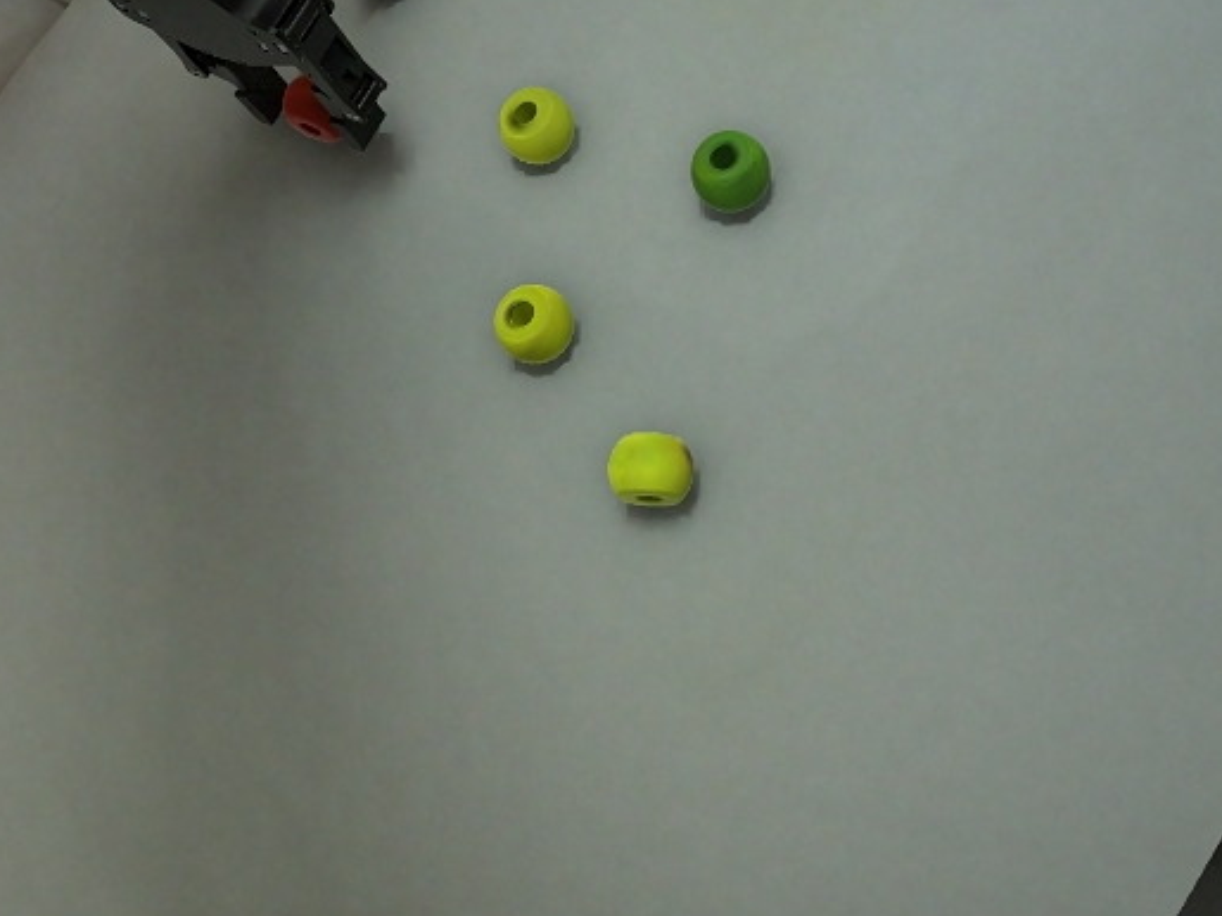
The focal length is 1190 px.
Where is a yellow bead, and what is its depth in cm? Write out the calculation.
Pixel: (535, 129)
Edges: (498, 125), (574, 125)
Size in the image = 574 - 498 = 76 px
Physical size ~ 2.8 cm
Distance from the camera = focal length * physical size / size in the image = 1190 * 2.8 / 76 = 43.8 cm
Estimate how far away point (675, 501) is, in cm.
39.3
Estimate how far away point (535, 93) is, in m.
0.45
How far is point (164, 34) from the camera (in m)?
0.44
